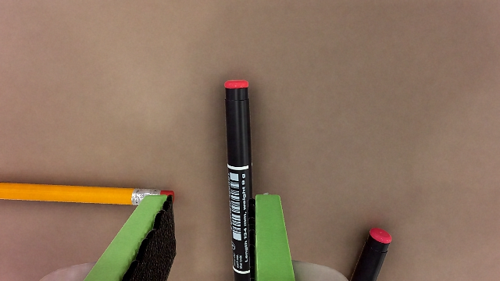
Question: Find: distance between gripper tips and the yellow-orange writing utensil located at 122,193. I need it in m.
Answer: 0.054

Question: In this image, is the black pen located at 370,248 less than 0.2 m from the tips of the fingers?
Answer: Yes

Question: How far should the end effector advance along its axis to be level with the spot at 214,261 (m)?
Answer: 0.037

Question: Aligning with the spot at 308,68. Lateral correction? Vertical correction (m)? Use signs: + is right and down.
Answer: 0.035, -0.046

Question: The spot at 453,154 is the target. How far do I shift sideways and vertically to align (m)? Positive means right and down.
Answer: 0.101, -0.009

Question: From the fingertips, how far forward (along the gripper axis) is the spot at 453,154 (m)?
Answer: 0.038

Question: How far is the spot at 308,68 beyond where the jaws currently end, along the gripper axis (m)?
Answer: 0.039

